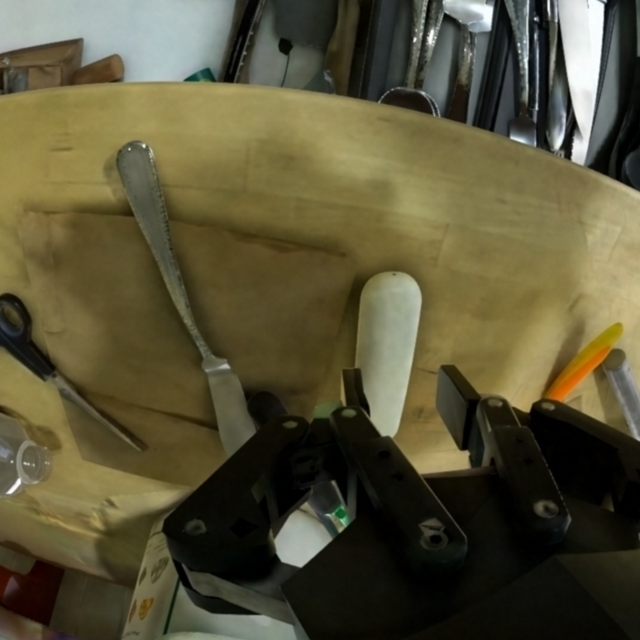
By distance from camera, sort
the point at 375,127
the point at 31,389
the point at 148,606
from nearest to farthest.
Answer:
the point at 375,127 < the point at 148,606 < the point at 31,389

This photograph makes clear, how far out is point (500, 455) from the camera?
8.7 cm

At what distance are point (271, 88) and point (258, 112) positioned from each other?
0.036 feet

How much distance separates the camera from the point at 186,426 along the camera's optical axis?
0.762 feet

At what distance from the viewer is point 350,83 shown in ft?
0.95

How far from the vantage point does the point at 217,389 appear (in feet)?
0.69

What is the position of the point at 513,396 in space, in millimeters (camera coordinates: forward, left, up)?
(230, -125, -50)

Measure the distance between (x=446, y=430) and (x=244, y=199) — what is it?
192 mm

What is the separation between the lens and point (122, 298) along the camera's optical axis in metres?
0.18

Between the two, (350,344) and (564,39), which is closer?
(350,344)

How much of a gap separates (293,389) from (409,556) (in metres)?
0.16

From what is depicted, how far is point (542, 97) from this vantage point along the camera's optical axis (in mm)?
268

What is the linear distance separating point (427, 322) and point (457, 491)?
121mm

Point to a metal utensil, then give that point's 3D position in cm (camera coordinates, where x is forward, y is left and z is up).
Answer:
(144,183), at (14.9, 7.5, 5.8)

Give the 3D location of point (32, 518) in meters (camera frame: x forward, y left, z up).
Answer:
(0.350, 0.359, -0.243)

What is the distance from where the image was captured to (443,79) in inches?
10.93

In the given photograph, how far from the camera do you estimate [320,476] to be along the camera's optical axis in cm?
11.4
